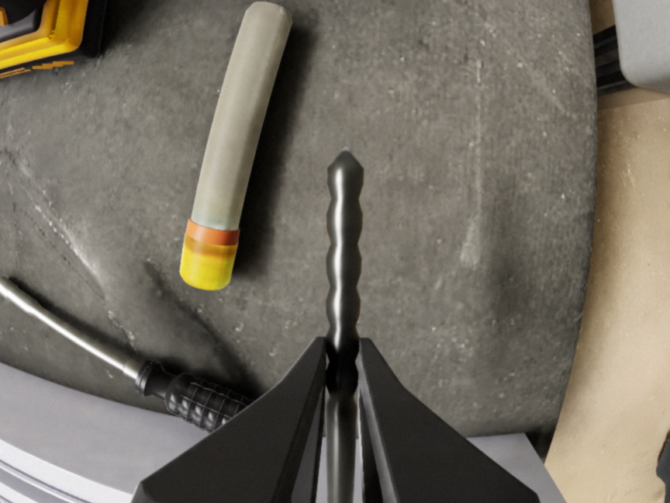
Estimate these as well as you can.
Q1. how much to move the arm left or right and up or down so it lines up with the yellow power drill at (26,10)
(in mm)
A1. 173 millimeters to the left; 131 millimeters up

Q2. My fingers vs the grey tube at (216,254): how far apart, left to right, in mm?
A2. 64 millimeters to the left

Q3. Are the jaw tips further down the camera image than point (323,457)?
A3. no

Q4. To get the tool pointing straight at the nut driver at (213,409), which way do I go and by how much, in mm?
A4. 77 millimeters to the left; 98 millimeters down

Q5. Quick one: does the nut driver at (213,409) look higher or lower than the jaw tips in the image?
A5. lower

